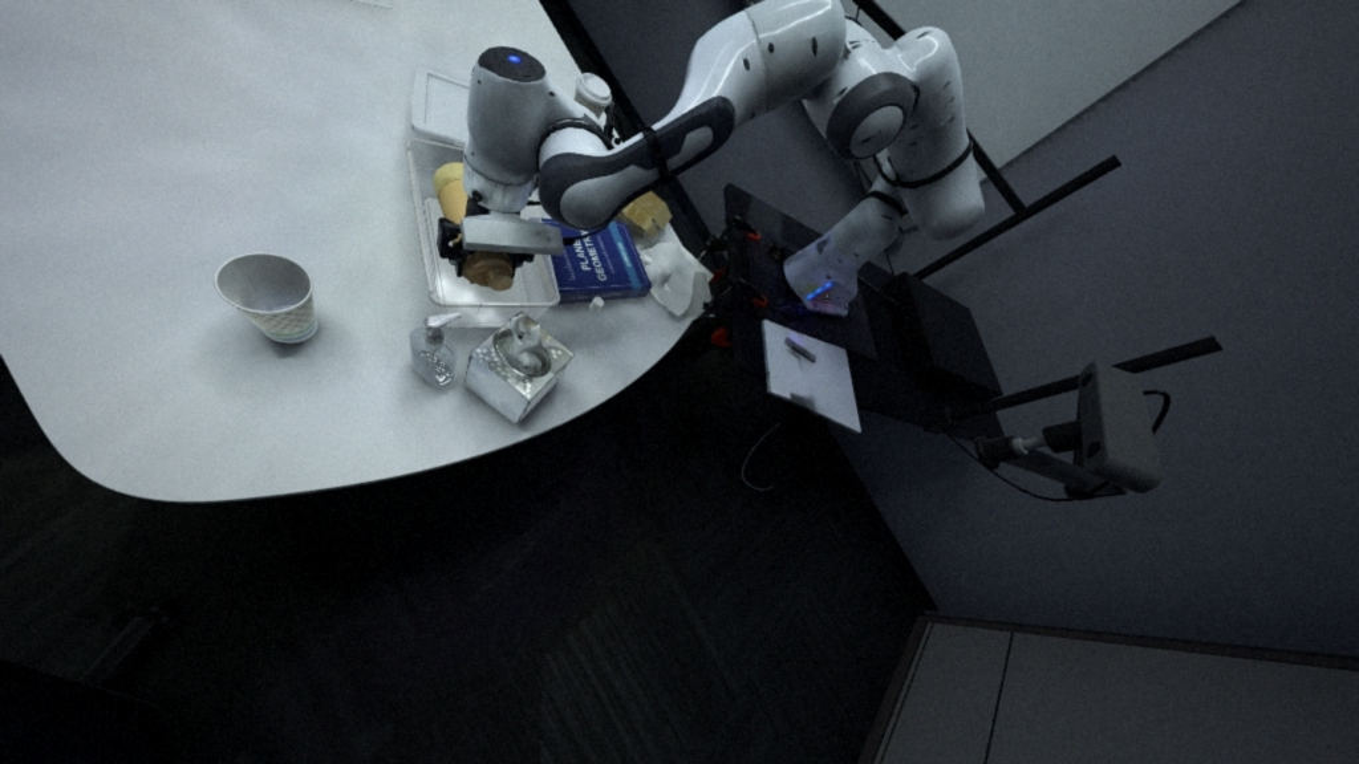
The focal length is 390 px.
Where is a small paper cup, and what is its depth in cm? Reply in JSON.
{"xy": [252, 291], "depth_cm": 53.5}
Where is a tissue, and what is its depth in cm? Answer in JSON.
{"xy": [523, 350], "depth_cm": 55.8}
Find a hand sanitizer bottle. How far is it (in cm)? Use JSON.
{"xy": [426, 357], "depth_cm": 57.4}
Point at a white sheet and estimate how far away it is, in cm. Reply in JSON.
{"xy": [674, 271], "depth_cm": 103.6}
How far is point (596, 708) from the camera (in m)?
1.209
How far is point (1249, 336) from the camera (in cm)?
107.3
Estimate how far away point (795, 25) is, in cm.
44.6
